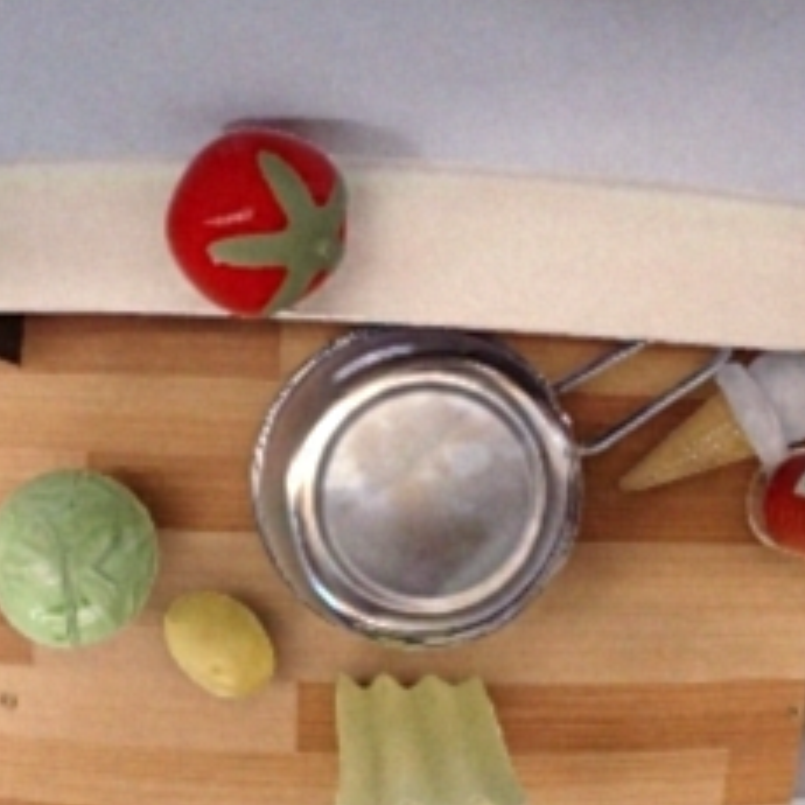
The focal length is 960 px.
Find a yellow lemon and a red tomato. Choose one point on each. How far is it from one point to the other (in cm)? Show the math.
Yellow lemon: pixel (218, 663), depth ≈ 33.5 cm
Red tomato: pixel (281, 194), depth ≈ 19.0 cm
Difference in the image plane ≈ 13.3 cm
Depth difference = 33.5 − 19.0 = 14.5 cm
Distance = √(difference in the image plane² + depth difference²) = √(13.3² + 14.5²) = 19.7 cm
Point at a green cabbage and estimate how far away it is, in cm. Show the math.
Location: (85, 561)
Opposite edges: (71, 469), (71, 647)
Apparent size = 647 − 469 = 178 px
Real size ≈ 6.2 cm
Distance from the camera = focal length × real size ÷ apparent size = 960 × 6.2 ÷ 178 = 33.4 cm
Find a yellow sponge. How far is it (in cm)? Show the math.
Location: (432, 747)
Opposite edges: (340, 787), (521, 787)
Apparent size = 521 − 340 = 181 px
Real size ≈ 5.6 cm
Distance from the camera = focal length × real size ÷ apparent size = 960 × 5.6 ÷ 181 = 29.7 cm
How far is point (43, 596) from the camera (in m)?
0.30
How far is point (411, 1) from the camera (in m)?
0.14
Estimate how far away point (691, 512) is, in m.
0.38
